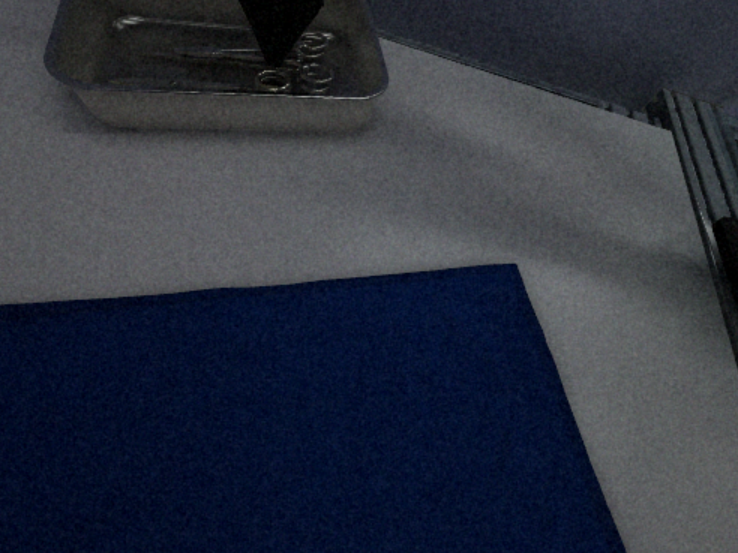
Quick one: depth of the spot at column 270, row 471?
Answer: 21.7 centimeters from the camera.
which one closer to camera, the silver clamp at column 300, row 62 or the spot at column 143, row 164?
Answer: The spot at column 143, row 164 is nearer the lens.
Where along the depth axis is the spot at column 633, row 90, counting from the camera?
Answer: About 46.7 centimeters.
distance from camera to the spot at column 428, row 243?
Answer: It's about 29.9 centimeters away.
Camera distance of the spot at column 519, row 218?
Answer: The spot at column 519, row 218 sits about 32.6 centimeters away.
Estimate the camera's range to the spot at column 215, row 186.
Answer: It's 29.3 centimeters away.
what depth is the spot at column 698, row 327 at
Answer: I'd say 30.4 centimeters.
